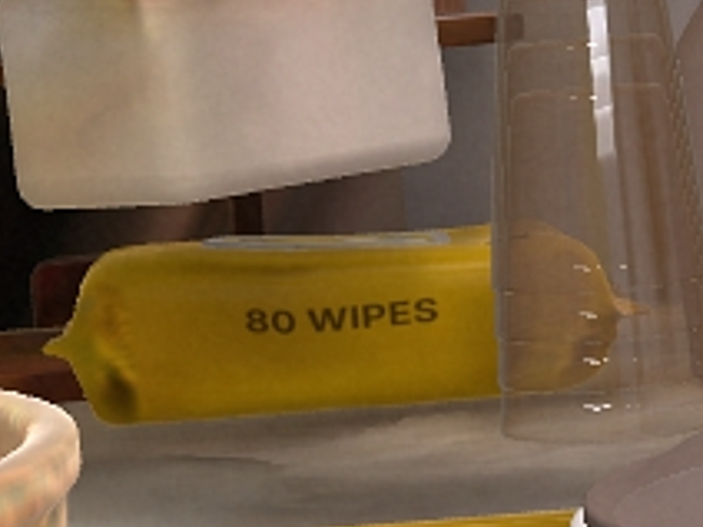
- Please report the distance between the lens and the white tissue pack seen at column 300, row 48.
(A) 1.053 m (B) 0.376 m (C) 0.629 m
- A
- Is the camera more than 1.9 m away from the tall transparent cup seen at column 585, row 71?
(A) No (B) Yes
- A
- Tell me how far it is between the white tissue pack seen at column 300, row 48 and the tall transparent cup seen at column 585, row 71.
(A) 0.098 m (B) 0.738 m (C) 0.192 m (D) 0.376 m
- A
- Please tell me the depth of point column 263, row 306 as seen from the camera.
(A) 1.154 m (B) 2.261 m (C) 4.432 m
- A
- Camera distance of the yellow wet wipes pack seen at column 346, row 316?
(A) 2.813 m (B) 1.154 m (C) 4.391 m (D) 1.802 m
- B
